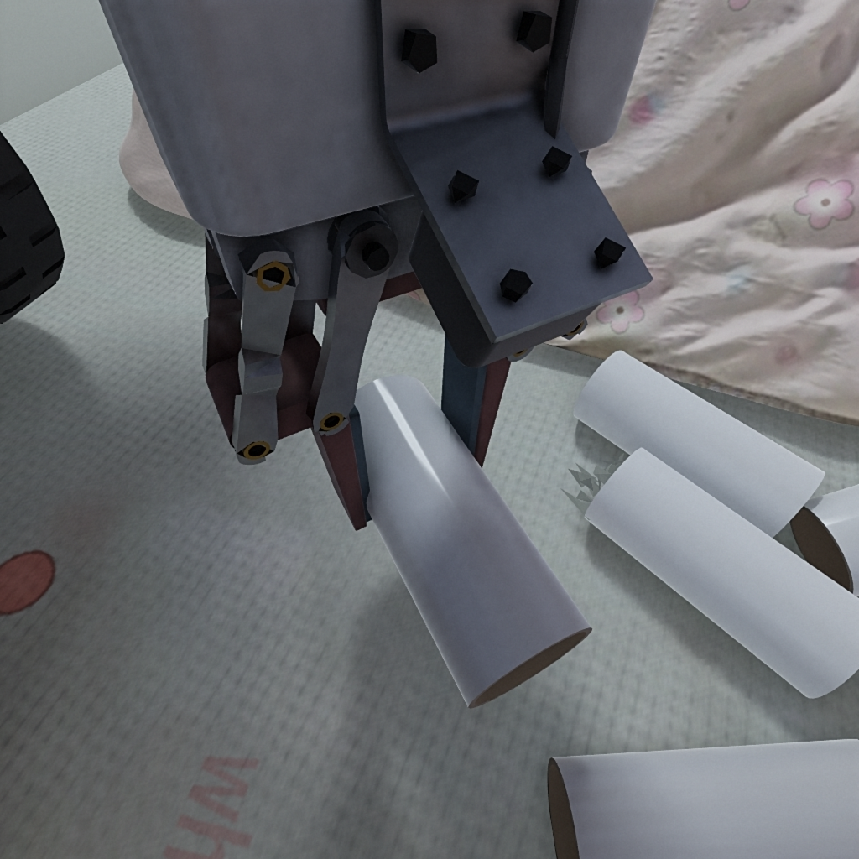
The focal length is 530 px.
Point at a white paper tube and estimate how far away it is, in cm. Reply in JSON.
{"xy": [508, 583], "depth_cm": 14.1}
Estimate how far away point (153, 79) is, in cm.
6.4
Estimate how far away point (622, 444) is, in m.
0.257
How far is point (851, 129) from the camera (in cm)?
24.5
